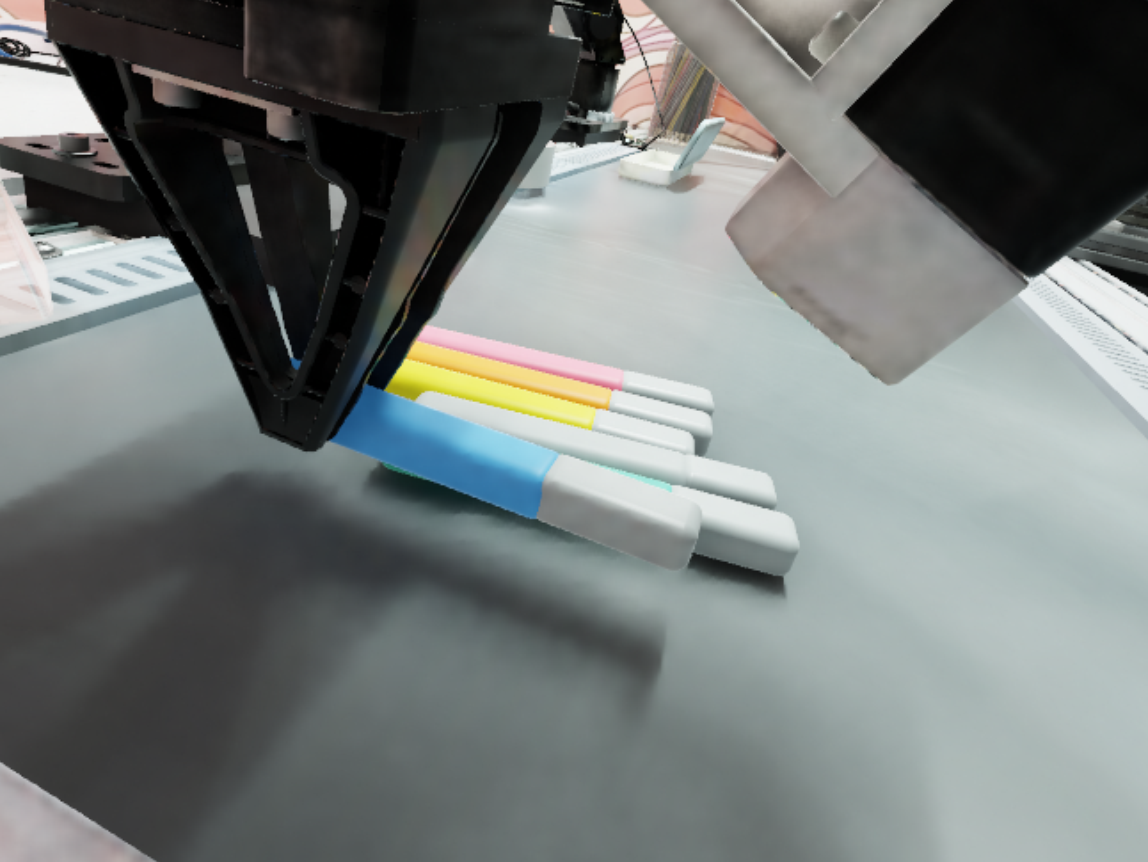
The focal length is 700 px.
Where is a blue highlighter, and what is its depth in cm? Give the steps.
Position in the image: (514, 480)
Edges: (348, 414), (542, 484)
Span in pixels = √((542 − 348)² + (484 − 414)²) = 206 px
Actual span ≈ 4.1 cm
Depth = focal length × actual span / span in pixels = 700 × 4.1 / 206 = 13.9 cm
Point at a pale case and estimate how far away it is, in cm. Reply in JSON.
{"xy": [661, 160], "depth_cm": 75.6}
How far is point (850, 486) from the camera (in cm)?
19.8
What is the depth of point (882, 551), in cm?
17.1
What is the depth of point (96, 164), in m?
0.269
